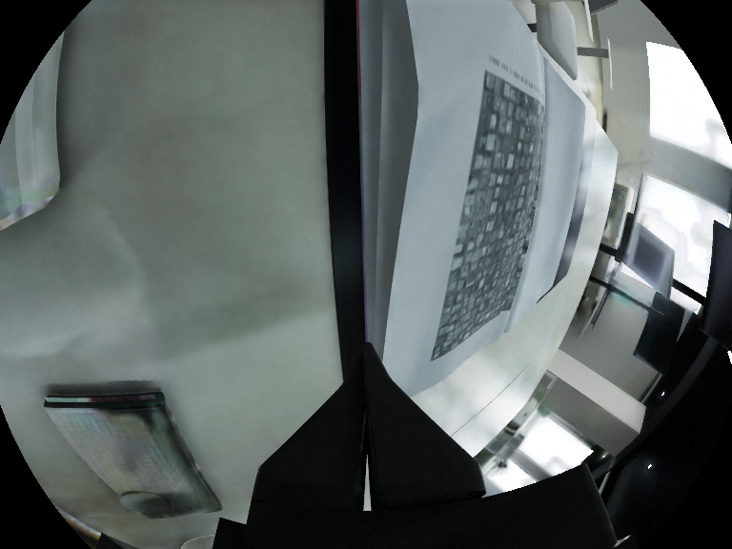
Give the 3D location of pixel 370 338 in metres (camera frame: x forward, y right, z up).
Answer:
(0.155, 0.003, -0.038)

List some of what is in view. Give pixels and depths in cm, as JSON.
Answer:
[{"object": "phone", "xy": [146, 423], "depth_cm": 8.5}]

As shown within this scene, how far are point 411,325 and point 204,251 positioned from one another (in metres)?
0.114

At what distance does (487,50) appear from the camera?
82mm

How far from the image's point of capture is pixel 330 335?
14.3 centimetres

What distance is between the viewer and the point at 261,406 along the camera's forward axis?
136 millimetres

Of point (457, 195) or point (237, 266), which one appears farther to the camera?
point (457, 195)

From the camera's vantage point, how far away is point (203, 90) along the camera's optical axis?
65mm

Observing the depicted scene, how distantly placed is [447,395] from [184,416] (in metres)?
0.273

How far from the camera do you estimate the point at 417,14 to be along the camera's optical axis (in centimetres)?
6.1

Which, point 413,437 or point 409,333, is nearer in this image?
point 413,437

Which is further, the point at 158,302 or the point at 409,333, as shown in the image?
the point at 409,333

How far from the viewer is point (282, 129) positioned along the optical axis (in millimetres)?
87

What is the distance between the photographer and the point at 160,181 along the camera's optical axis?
0.070 m

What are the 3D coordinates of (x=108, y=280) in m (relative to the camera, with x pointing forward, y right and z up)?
(0.069, -0.099, -0.002)

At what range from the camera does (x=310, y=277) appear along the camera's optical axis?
12.2 cm

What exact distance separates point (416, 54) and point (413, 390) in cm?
22.3

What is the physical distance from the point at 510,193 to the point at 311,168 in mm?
133
